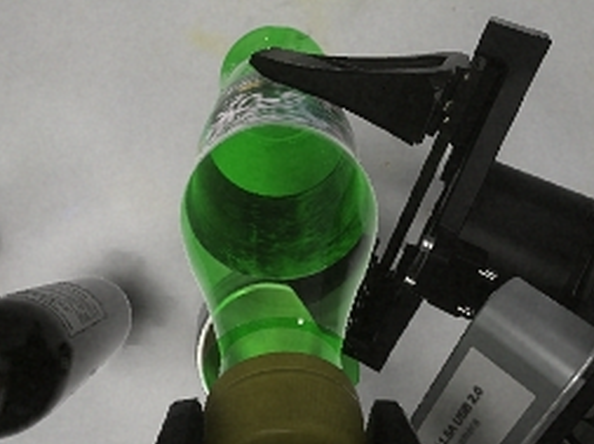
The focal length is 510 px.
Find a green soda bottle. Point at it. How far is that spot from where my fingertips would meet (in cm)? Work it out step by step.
Where the fingertips would meet: pixel (284, 434), depth ≈ 9.9 cm
Green soda bottle: pixel (294, 158), depth ≈ 13.9 cm
Ahead = object depth - fingertip depth = 13.9 - 9.9 = 4.0 cm
Right of the fingertips ≈ 0.4 cm
Down from the fingertips ≈ -5.5 cm
Distance = sqrt(ahead^2 + right^2 + down^2) = sqrt(4.0^2 + 0.4^2 + (-5.5)^2) = 6.8 cm
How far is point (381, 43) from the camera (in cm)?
40.7
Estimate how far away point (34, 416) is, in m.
0.216
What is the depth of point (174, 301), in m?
0.377
